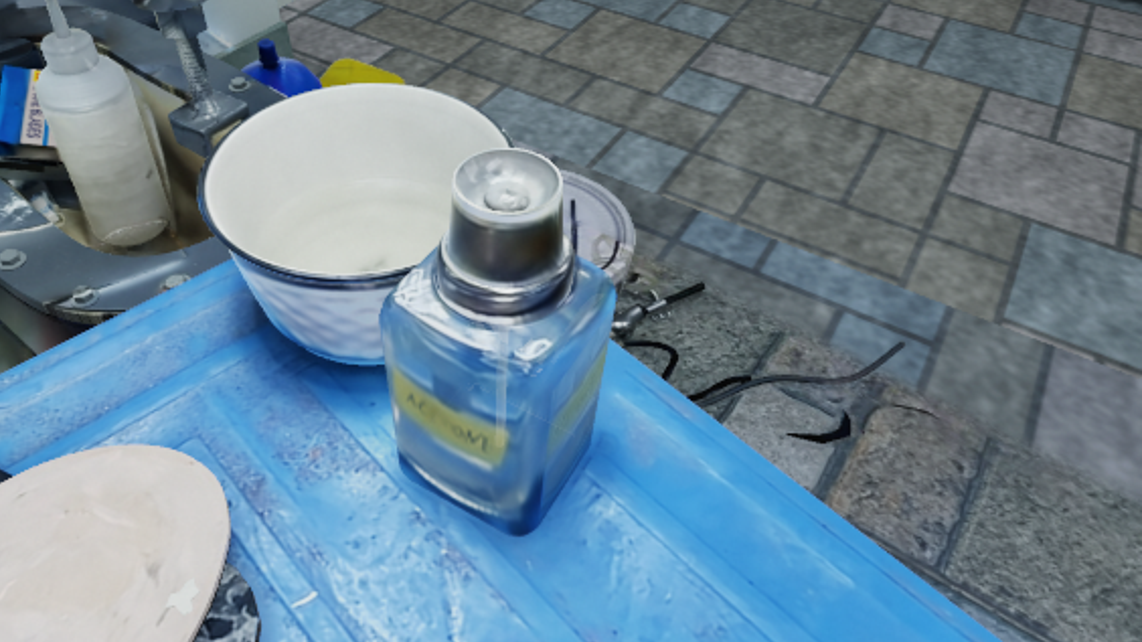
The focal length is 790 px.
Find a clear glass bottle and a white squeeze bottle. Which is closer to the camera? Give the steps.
Clear glass bottle: at (531, 397), depth: about 20.6 cm
White squeeze bottle: at (94, 132), depth: about 54.3 cm
Depths: 20.6 < 54.3
Answer: clear glass bottle
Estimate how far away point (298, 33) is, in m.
1.514
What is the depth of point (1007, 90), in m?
1.403
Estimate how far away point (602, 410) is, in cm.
30.2
